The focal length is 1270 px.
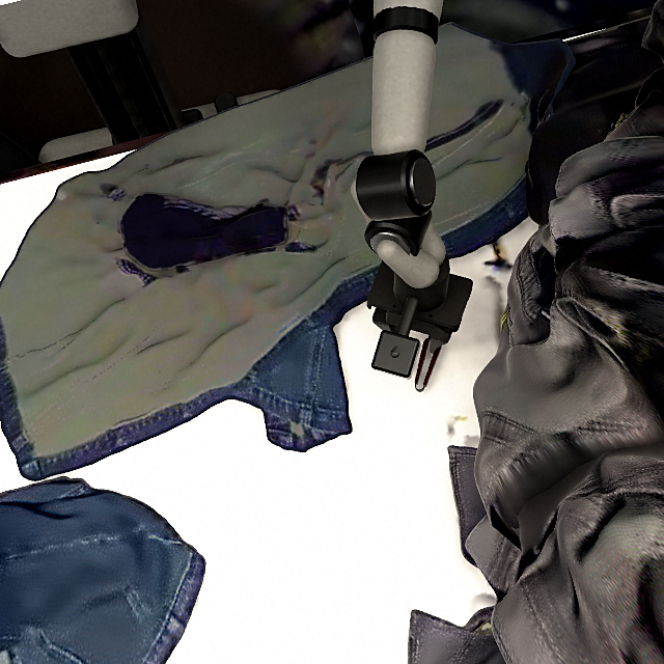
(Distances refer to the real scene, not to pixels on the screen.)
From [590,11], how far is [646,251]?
765 mm

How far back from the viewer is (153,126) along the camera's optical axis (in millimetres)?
1988

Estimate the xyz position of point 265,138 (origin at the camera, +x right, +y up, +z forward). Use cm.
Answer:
(-8.2, 23.8, 156.4)

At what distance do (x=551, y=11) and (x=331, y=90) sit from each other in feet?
1.511

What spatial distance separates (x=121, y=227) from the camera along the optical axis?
154.3cm

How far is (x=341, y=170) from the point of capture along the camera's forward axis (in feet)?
4.994

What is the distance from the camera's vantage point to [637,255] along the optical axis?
46.90 inches

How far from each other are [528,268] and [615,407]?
189 mm

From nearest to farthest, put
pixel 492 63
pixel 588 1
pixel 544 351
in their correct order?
1. pixel 544 351
2. pixel 492 63
3. pixel 588 1

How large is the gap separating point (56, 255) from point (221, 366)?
0.837ft

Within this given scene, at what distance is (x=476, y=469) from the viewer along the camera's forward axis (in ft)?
4.177

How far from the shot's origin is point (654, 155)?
126.9 cm

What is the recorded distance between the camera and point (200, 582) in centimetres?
139.8

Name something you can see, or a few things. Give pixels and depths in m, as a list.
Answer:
- small dark red snips [420,363]: 1.456 m

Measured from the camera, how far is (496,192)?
1516 millimetres

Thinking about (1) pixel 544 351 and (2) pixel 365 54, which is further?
(2) pixel 365 54

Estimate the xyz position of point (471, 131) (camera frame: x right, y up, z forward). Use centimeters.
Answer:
(17.0, 24.4, 154.7)

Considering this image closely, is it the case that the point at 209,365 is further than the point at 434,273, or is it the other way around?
the point at 209,365
